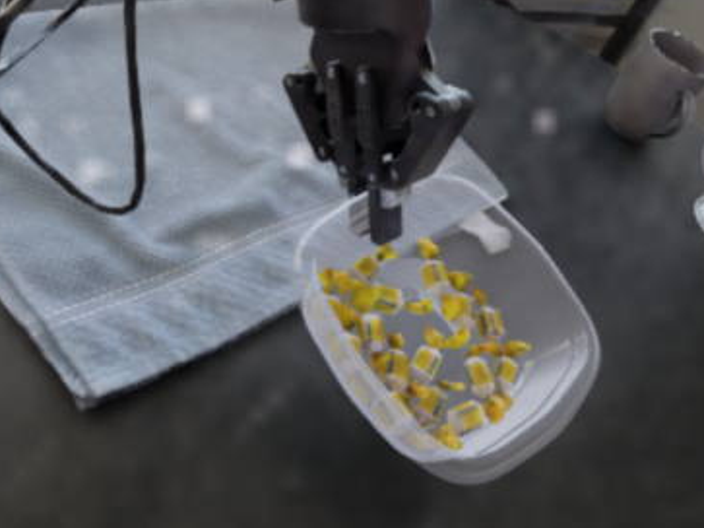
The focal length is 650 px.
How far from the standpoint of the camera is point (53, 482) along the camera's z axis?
0.348m

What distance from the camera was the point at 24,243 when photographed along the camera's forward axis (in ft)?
1.368

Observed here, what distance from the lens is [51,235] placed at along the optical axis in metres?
0.425

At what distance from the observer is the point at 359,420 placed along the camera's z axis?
423 millimetres

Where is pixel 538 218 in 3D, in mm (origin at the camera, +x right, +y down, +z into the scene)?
(180, -46, 607)

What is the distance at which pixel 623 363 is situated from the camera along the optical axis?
1.731 feet

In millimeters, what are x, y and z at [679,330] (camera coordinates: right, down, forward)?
(300, 59, 575)

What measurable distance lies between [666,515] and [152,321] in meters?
0.374

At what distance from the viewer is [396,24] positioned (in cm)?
30.9

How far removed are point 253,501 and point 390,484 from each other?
0.279 feet

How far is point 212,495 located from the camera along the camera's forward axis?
0.368 metres

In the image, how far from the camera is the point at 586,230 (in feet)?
2.036
